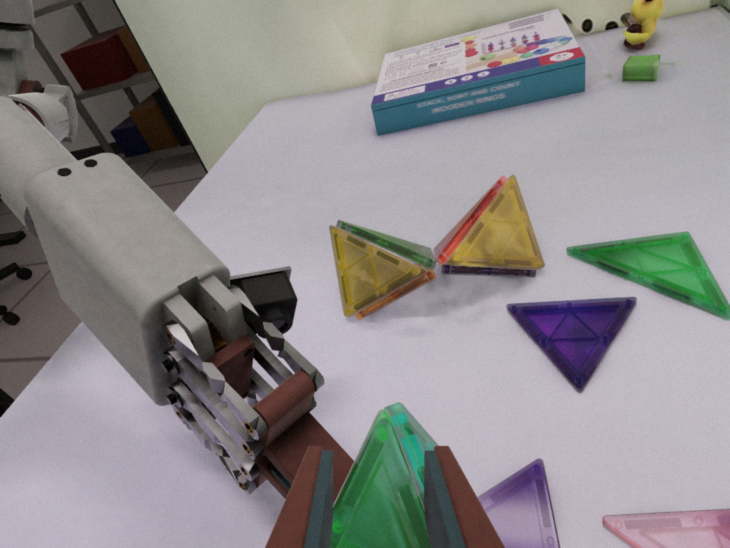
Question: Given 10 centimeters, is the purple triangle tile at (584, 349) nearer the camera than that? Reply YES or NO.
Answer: NO

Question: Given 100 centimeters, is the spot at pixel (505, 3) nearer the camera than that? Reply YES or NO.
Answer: YES

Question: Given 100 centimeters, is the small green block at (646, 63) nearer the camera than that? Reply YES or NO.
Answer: YES

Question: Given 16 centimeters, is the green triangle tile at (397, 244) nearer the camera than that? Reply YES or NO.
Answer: NO

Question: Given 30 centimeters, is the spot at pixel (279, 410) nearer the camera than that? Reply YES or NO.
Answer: YES

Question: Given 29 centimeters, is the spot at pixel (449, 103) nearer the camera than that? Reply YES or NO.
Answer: NO

